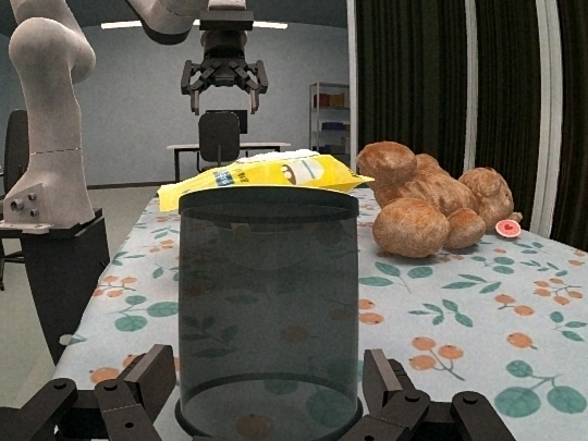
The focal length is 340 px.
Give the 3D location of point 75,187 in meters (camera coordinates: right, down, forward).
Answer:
(-0.409, -0.058, 0.550)

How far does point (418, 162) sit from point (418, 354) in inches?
18.42

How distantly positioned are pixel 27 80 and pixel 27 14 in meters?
0.16

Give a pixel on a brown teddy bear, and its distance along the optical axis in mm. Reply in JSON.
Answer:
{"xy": [466, 210], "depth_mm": 481}

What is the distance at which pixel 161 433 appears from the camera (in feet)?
0.53

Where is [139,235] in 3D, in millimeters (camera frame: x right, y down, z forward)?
(-260, 27, 537)

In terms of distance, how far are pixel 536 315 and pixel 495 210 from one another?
0.30 m

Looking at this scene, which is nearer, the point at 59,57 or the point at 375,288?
the point at 375,288

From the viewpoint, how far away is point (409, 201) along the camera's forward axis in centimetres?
43.0

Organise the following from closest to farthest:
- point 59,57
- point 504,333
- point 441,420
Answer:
1. point 441,420
2. point 504,333
3. point 59,57

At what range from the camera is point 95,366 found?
0.21 metres

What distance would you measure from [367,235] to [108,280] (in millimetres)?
395

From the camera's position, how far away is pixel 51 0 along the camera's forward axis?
1.460ft

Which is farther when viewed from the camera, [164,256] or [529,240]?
[529,240]

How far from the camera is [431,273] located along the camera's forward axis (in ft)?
1.30

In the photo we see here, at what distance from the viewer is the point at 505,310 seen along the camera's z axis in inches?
11.53

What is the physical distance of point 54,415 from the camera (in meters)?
0.07

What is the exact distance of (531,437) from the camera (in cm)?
14.1
